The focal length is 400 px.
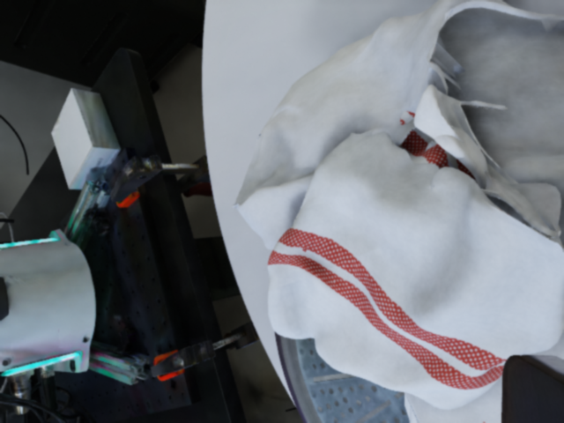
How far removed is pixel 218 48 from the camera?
0.428 metres

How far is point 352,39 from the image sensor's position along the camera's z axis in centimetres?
32.1

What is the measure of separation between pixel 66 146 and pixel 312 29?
38.0 centimetres

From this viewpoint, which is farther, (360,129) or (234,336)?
(234,336)

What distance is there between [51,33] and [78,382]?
48.00 inches

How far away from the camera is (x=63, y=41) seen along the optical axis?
54.62 inches

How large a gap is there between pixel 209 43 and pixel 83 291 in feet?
1.037

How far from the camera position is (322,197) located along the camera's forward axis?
21.1 centimetres

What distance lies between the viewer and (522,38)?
0.190 metres

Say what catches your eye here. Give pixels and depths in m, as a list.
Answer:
- white box (92, 99): 0.541 m

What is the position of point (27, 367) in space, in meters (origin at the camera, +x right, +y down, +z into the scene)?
(-0.279, 0.172, 0.440)

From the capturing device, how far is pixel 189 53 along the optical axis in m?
1.677

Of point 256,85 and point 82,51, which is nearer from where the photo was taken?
point 256,85

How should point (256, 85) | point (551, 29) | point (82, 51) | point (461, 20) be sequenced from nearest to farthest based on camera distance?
point (551, 29) → point (461, 20) → point (256, 85) → point (82, 51)

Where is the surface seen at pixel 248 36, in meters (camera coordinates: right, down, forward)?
(-0.034, -0.174, 0.399)

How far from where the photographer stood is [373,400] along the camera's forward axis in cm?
23.8

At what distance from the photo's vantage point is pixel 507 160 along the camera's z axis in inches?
6.61

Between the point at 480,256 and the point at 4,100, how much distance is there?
6.031ft
